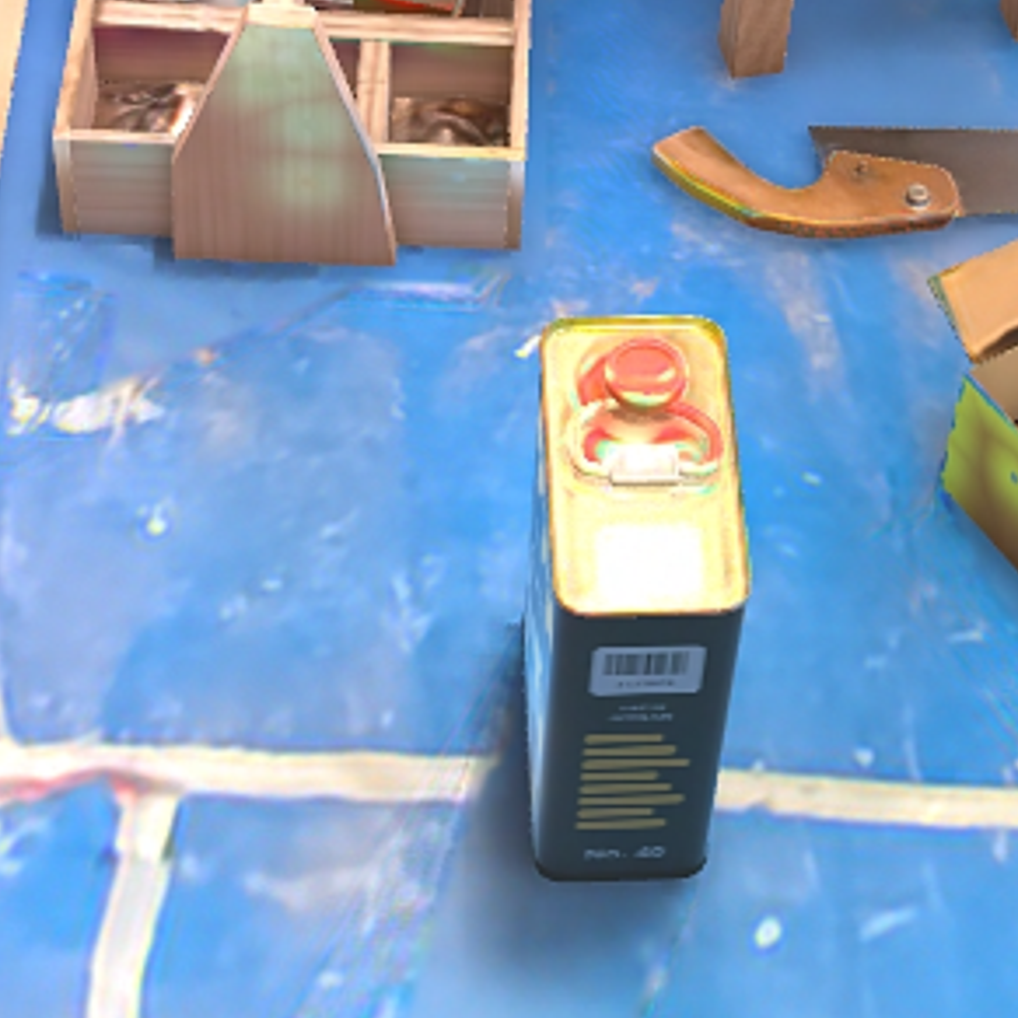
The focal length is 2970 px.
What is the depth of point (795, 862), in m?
1.494
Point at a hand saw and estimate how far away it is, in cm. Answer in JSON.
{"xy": [995, 180], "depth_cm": 181.3}
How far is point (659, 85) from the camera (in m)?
1.853
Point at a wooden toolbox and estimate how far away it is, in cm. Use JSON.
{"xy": [218, 183], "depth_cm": 167.4}
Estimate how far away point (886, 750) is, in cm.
154.3
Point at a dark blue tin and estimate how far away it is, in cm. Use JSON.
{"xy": [627, 515], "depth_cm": 134.2}
